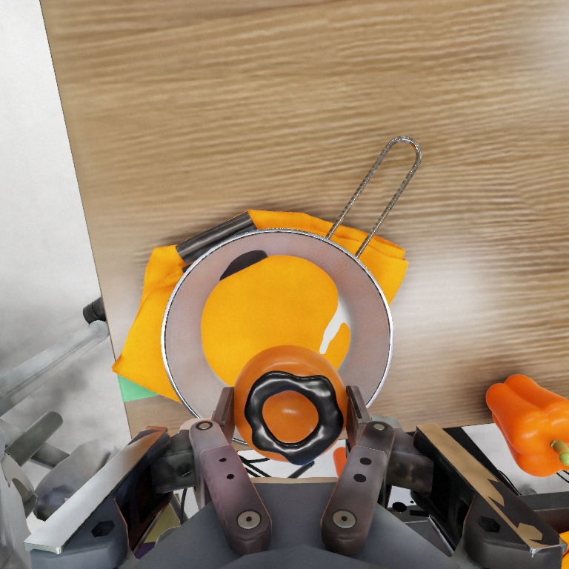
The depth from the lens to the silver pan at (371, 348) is 0.240 m.
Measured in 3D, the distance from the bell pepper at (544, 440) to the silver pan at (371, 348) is 0.111 m.
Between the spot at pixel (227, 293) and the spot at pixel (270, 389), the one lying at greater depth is the spot at pixel (227, 293).
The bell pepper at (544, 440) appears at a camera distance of 0.225 m.
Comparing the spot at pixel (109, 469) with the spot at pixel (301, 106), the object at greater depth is the spot at pixel (301, 106).
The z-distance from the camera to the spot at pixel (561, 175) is 0.249 m.
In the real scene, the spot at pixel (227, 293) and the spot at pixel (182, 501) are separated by 0.603 m, point to point.
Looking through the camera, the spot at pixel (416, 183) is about 0.248 m away.
